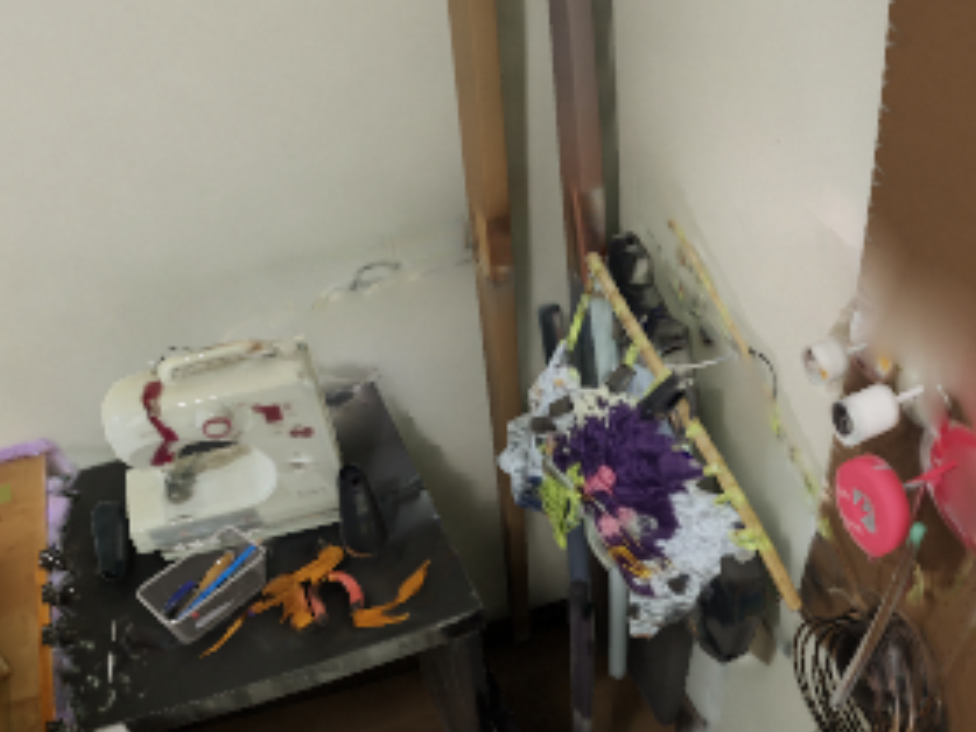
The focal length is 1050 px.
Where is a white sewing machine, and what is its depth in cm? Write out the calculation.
Pixel: (281, 495)
Opposite edges: (126, 465), (328, 420)
Apparent size = sqrt((328 - 126)^2 + (465 - 420)^2) = 207 px
Actual size ≈ 25.4 cm
Depth = focal length * actual size / apparent size = 1050 * 25.4 / 207 = 128.8 cm
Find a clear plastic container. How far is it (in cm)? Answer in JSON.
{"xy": [236, 590], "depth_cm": 122.6}
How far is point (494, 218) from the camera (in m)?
1.379
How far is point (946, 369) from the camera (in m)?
0.853
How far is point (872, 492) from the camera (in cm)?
82.9
